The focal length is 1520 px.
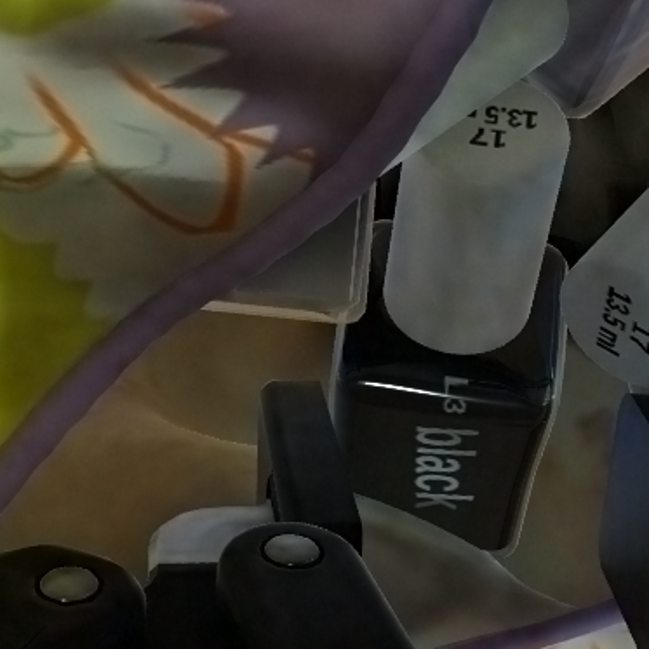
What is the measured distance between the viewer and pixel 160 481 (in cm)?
19.1

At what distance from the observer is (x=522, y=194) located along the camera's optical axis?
0.154m

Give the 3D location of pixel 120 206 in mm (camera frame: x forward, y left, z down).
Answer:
(136, 18, -11)

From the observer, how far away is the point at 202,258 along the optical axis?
141mm

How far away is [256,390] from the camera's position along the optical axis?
25.1 centimetres

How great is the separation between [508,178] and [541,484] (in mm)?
87

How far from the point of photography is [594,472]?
0.227 meters

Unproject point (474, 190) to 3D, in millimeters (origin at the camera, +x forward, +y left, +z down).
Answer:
(153, -15, -13)

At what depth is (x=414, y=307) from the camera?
0.170 m

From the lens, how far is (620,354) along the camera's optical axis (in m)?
0.164

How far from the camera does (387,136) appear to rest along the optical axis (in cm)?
12.2

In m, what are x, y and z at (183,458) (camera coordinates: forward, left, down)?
(0.196, 0.018, 0.017)

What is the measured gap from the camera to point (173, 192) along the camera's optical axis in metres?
0.133
